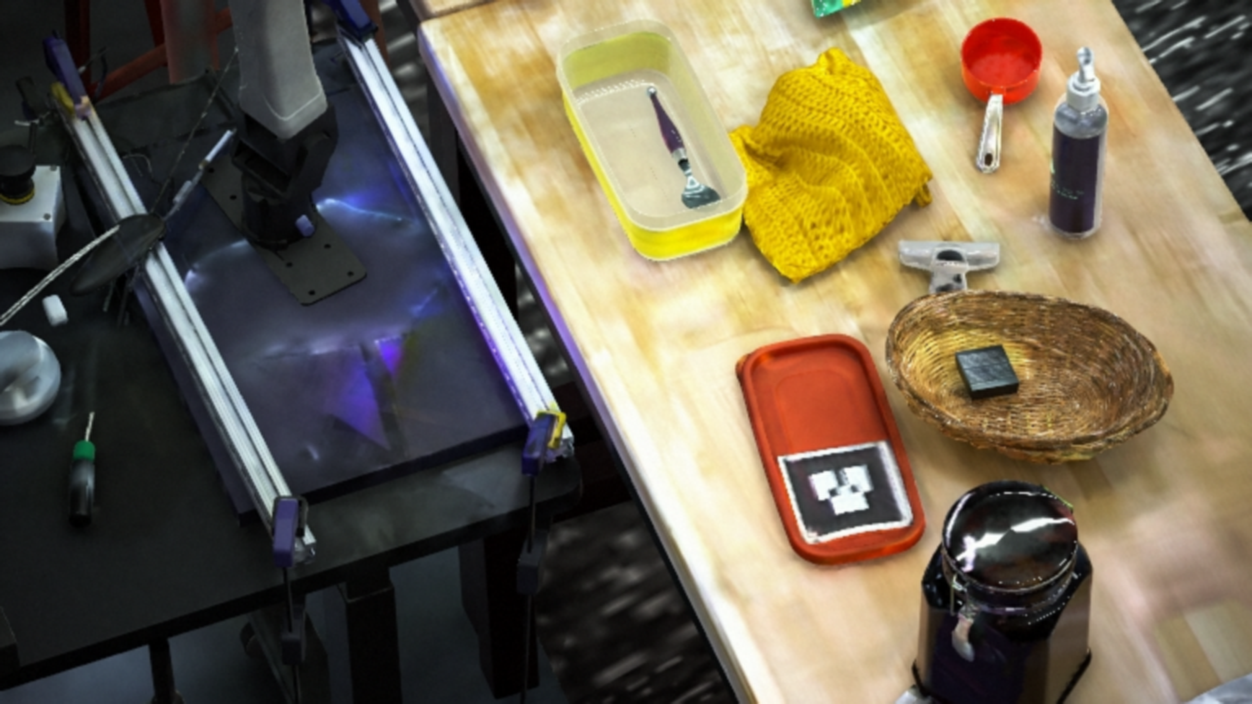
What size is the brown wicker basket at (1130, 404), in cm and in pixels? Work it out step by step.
Actual span ≈ 22.5 cm
Opposite edges: (888, 371), (1157, 371)
Span in the image = 1157 - 888 = 269 px
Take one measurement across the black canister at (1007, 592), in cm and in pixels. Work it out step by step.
Actual span ≈ 13.9 cm
Opposite edges: (921, 591), (1091, 594)
Span in the image = √((1091 - 921)² + (594 - 591)²) = 170 px
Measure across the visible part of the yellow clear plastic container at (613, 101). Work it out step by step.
Actual span ≈ 12.0 cm
Opposite edges: (592, 169), (713, 108)
Span in the image = √((713 - 592)² + (169 - 108)²) = 136 px
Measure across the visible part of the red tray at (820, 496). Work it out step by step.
Actual span ≈ 12.3 cm
Opposite edges: (764, 471), (898, 427)
Span in the image = √((898 - 764)² + (471 - 427)²) = 141 px
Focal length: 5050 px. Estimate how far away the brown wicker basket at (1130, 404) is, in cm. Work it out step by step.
Distance = focal length · actual span / span in the image = 5050 · 22.5 / 269 = 422.4 cm
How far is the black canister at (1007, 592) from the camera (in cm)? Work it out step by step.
Distance = focal length · actual span / span in the image = 5050 · 13.9 / 170 = 412.9 cm
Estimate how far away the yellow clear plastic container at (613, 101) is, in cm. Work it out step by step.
Distance = focal length · actual span / span in the image = 5050 · 12.0 / 136 = 445.6 cm
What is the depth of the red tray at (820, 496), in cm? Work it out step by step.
Distance = focal length · actual span / span in the image = 5050 · 12.3 / 141 = 440.5 cm
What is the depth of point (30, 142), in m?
4.63
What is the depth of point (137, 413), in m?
4.46
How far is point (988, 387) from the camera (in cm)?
426.7
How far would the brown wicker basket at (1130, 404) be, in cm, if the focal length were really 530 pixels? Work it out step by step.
Distance = focal length · actual span / span in the image = 530 · 22.5 / 269 = 44.3 cm
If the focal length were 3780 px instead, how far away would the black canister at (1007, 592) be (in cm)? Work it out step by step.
Distance = focal length · actual span / span in the image = 3780 · 13.9 / 170 = 309.1 cm
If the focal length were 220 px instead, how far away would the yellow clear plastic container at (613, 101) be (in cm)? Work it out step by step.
Distance = focal length · actual span / span in the image = 220 · 12.0 / 136 = 19.4 cm
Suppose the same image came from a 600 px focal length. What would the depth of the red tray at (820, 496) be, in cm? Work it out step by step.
Distance = focal length · actual span / span in the image = 600 · 12.3 / 141 = 52.3 cm
